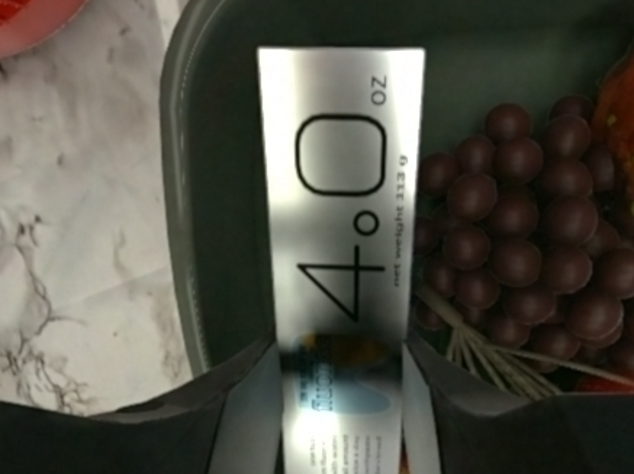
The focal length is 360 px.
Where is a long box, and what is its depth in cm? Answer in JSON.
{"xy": [338, 421], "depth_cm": 13.5}
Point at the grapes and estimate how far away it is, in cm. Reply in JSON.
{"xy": [579, 252], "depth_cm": 13.1}
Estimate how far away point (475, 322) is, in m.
0.172
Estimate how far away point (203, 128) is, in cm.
12.0
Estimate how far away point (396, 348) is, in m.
0.124
